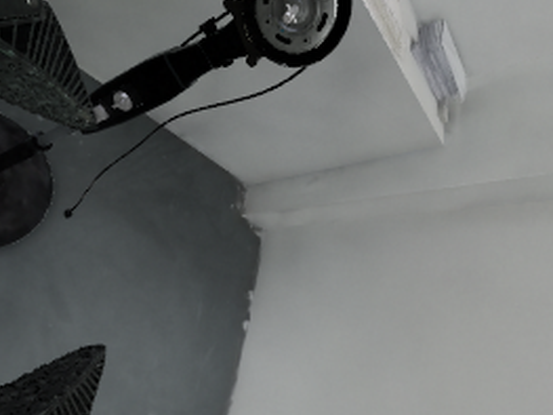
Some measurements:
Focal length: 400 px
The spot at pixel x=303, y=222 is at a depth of 1.82 metres.
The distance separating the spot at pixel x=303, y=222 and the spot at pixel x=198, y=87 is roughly 0.77 metres.
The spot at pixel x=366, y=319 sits 1.47 metres from the camera.
